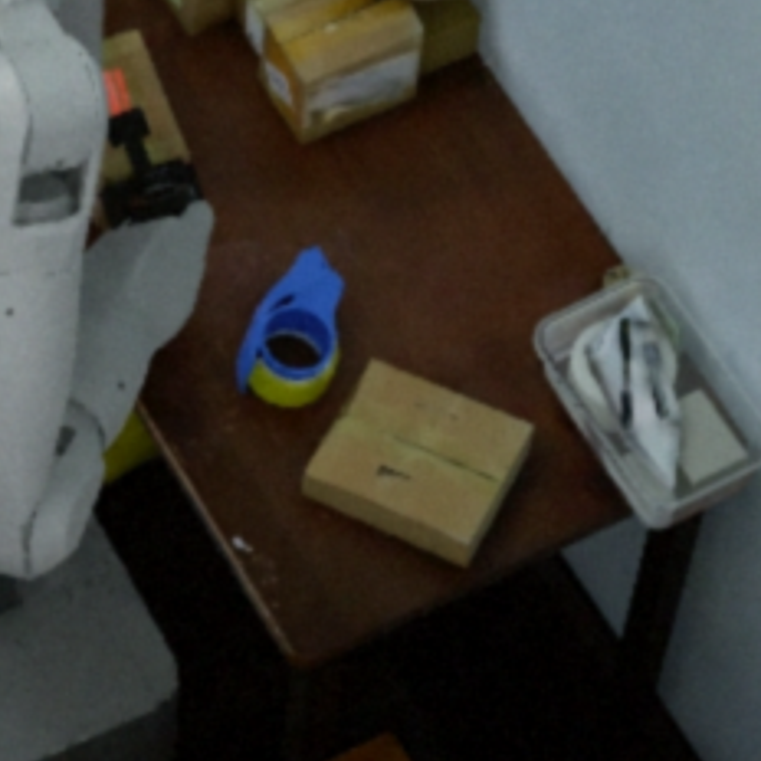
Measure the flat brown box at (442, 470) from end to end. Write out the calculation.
Physical span ≈ 19.2 cm
Edges: (334, 422), (502, 498)
Apparent span = √((502 - 334)² + (498 - 422)²) = 184 px
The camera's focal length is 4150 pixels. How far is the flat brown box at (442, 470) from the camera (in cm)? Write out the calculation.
Depth = focal length × physical span / apparent span = 4150 × 19.2 / 184 = 433.0 cm
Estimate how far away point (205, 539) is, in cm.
513.9
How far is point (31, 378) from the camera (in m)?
3.711
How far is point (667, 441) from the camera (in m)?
4.302
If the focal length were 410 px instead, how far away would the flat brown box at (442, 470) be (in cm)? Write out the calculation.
Depth = focal length × physical span / apparent span = 410 × 19.2 / 184 = 42.8 cm
